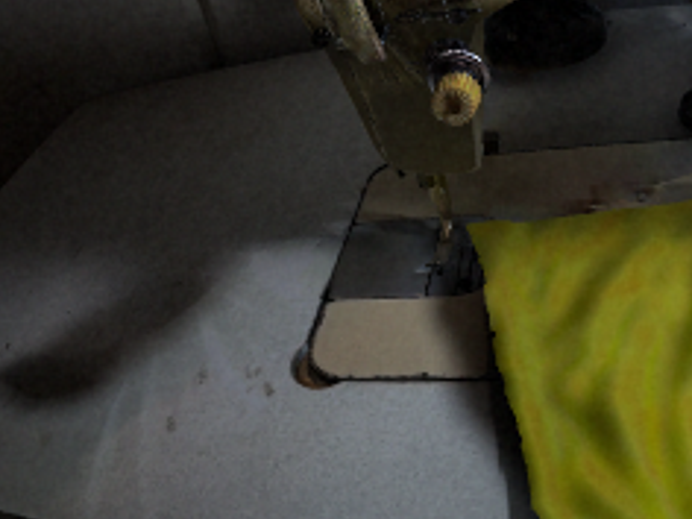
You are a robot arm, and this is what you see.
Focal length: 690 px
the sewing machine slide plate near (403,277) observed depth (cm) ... 37.6
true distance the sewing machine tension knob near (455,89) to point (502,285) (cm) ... 13.5
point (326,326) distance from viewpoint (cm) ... 36.4
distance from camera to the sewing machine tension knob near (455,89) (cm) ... 23.6
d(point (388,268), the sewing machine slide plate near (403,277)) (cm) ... 1.3
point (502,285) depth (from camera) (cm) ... 34.1
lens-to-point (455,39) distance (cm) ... 25.6
